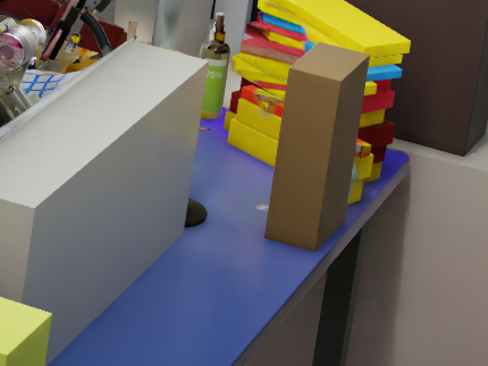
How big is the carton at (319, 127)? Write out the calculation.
Physical span: about 26.6 cm
Edges: (301, 247), (332, 44)
Span in the image = sqrt((332 - 301)^2 + (247 - 44)^2) = 205 px
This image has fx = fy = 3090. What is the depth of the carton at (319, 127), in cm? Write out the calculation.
Depth = focal length * physical span / span in the image = 3090 * 26.6 / 205 = 400.9 cm
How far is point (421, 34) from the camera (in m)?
4.357
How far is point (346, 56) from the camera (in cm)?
401.4
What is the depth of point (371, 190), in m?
4.223
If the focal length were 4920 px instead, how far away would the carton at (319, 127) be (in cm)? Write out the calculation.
Depth = focal length * physical span / span in the image = 4920 * 26.6 / 205 = 638.4 cm
